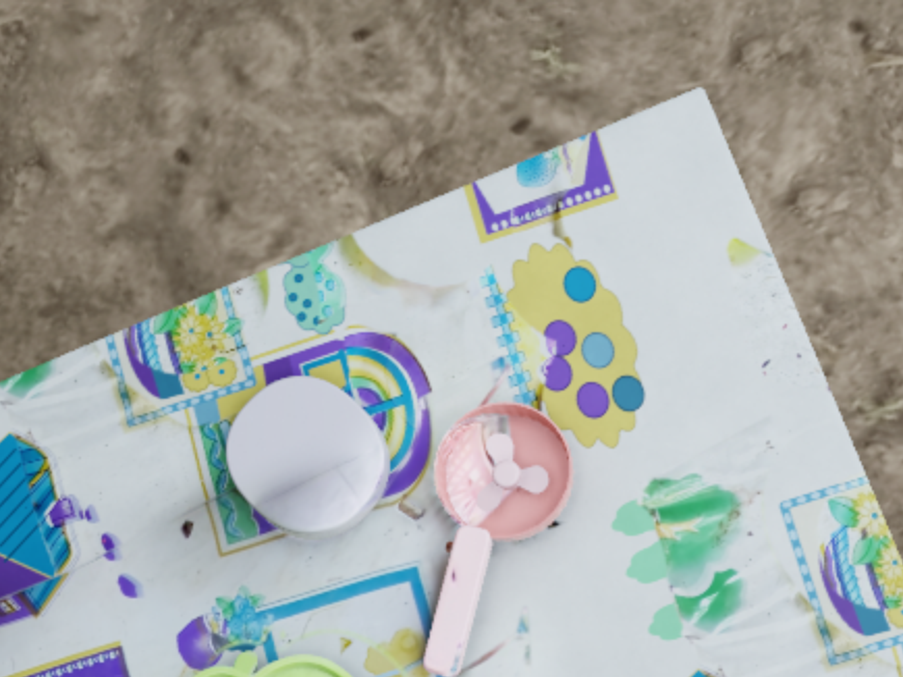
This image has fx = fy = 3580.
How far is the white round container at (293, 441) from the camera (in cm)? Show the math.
Physical size: about 13.0 cm
Edge pixels: (250, 400), (365, 515)
Size in the image = sqrt((365 - 250)^2 + (515 - 400)^2) = 163 px
Distance from the camera = focal length * physical size / size in the image = 3580 * 13.0 / 163 = 285.5 cm
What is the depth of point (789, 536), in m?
2.688
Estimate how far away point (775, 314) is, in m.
2.733
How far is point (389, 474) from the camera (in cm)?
276.7
